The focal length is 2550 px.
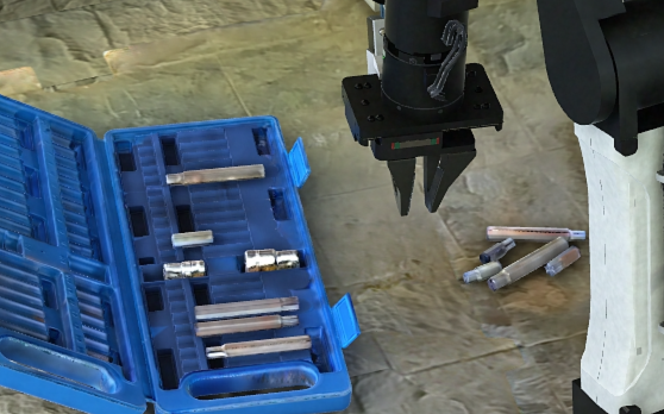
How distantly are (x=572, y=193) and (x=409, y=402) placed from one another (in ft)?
0.883

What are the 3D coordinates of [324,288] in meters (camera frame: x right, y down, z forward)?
(-0.006, 0.059, 1.842)

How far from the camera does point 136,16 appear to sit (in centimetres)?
214.2

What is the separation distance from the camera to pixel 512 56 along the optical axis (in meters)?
2.108

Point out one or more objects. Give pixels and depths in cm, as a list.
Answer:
- chrome socket adapter (273, 256): 185.8 cm

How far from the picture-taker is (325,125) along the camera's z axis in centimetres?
203.1

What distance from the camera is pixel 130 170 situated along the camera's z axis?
1961 millimetres

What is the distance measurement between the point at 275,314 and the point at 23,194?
0.208 m

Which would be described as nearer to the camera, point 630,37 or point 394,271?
point 630,37

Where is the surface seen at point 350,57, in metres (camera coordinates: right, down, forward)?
(0.015, -0.123, 2.106)

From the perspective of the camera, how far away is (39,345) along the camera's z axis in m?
1.724

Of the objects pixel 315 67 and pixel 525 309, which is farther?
pixel 315 67

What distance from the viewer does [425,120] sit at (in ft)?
5.719

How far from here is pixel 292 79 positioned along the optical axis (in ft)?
6.816

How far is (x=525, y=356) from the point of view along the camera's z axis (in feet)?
5.999

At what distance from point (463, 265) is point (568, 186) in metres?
0.128

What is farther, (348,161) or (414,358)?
(348,161)

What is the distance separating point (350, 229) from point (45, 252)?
247 millimetres
